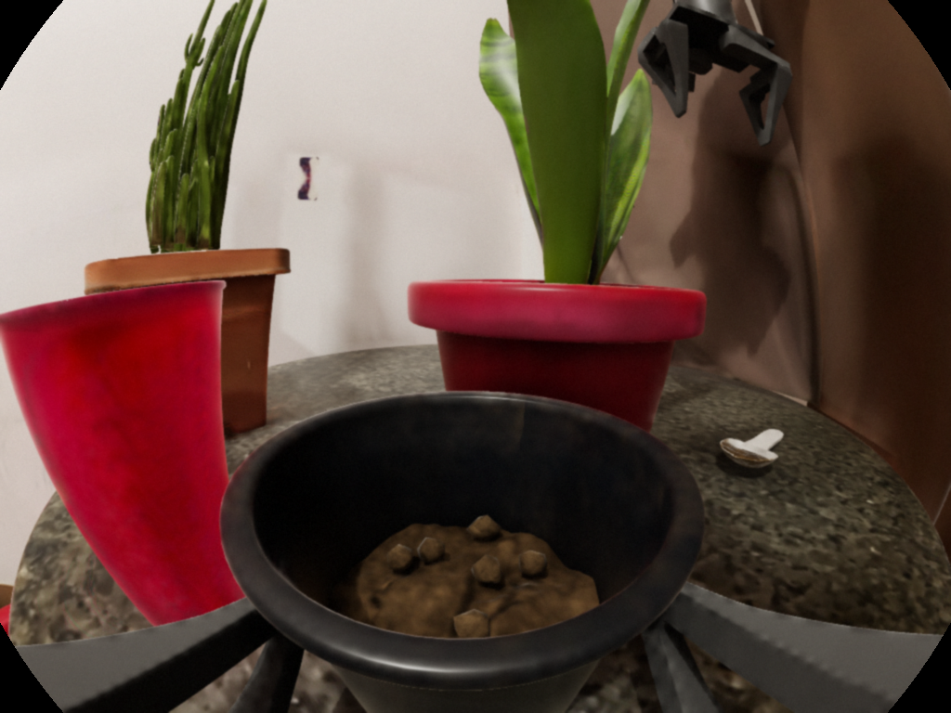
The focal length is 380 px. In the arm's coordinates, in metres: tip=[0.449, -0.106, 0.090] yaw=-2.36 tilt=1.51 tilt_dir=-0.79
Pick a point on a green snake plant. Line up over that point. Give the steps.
Green snake plant: pixel (560, 94)
Spot straight below the gripper: (472, 617)
Error right in the image: about 0.035 m
Error up in the image: about 0.081 m
Image right, in the arm's axes = (cos(yaw), sin(yaw)) = (cos(-2.36), sin(-2.36)) = (-0.710, -0.704)
Image up, in the arm's axes = (-sin(yaw), cos(yaw)) = (0.704, -0.710)
Move = error right * image right + error up * image up = 0.035 * (-0.710, -0.704) + 0.081 * (0.704, -0.710) = (0.032, -0.082) m
New position = tip + move = (0.449, -0.106) + (0.032, -0.082) = (0.481, -0.188) m
Distance to move = sqrt(0.032^2 + (-0.082)^2) = 0.088 m
Lined up already (within 0.02 m)? 0.088 >= 0.02, so no
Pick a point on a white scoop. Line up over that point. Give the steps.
White scoop: pixel (748, 453)
Spot straight below the gripper: (472, 617)
Error right in the image: about 0.186 m
Error up in the image: about 0.122 m
Image right, in the arm's axes = (cos(yaw), sin(yaw)) = (cos(-2.36), sin(-2.36)) = (-0.710, -0.704)
Image up, in the arm's axes = (-sin(yaw), cos(yaw)) = (0.704, -0.710)
Move = error right * image right + error up * image up = 0.186 * (-0.710, -0.704) + 0.122 * (0.704, -0.710) = (-0.046, -0.218) m
New position = tip + move = (0.449, -0.106) + (-0.046, -0.218) = (0.403, -0.324) m
Distance to move = sqrt((-0.046)^2 + (-0.218)^2) = 0.223 m
Lined up already (within 0.02 m)? 0.223 >= 0.02, so no
